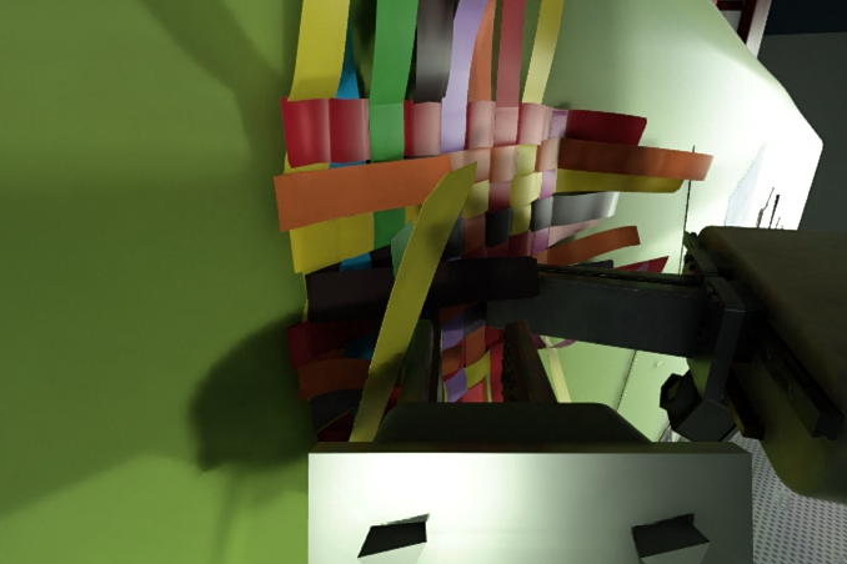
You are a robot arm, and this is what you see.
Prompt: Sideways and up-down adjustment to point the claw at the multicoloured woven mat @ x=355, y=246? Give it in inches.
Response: 1.4 inches to the left / 1.2 inches up

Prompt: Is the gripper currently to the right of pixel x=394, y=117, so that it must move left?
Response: Yep

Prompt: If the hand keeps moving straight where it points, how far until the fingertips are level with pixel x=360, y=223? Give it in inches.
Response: Roughly 0.5 inches

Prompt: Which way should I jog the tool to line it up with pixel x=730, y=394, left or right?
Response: Right

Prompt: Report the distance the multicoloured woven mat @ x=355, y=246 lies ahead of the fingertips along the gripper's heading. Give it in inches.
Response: Roughly 0.5 inches

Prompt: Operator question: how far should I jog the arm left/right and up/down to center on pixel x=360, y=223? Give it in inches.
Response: 1.3 inches to the left / 1.5 inches up

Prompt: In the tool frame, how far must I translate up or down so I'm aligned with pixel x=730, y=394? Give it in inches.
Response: 0.9 inches down

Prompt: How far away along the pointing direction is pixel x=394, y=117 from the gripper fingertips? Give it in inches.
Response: Roughly 0.9 inches

